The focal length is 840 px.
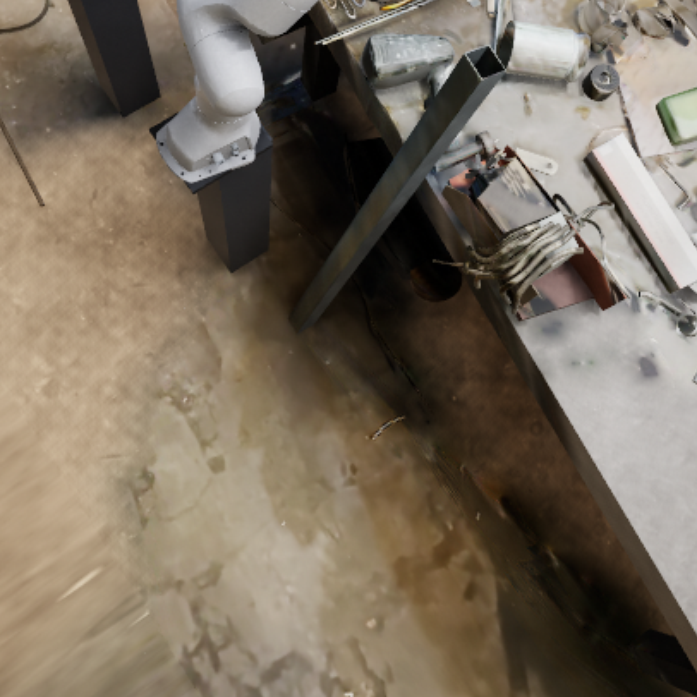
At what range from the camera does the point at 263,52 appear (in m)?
2.75

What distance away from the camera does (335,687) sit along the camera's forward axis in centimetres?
245.0

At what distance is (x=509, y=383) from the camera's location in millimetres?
2648

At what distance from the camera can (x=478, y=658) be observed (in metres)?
2.50

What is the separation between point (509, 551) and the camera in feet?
8.40

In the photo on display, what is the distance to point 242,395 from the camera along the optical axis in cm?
255.6

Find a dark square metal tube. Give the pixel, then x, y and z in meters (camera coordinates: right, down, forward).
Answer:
[459, 103], at (0.199, -0.440, 1.481)

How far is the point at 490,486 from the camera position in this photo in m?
2.59

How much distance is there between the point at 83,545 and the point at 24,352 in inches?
23.13

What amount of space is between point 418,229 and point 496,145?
355mm

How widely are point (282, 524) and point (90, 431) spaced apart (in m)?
0.63

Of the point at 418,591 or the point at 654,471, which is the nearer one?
the point at 654,471

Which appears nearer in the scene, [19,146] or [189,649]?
[189,649]

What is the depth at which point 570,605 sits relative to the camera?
8.381ft

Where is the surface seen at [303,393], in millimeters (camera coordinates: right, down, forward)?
(-138, 136, 2576)

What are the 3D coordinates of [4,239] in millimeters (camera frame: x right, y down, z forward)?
(-1049, -334, 2563)

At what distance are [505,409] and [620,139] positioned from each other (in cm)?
107.6

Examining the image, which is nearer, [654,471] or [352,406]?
[654,471]
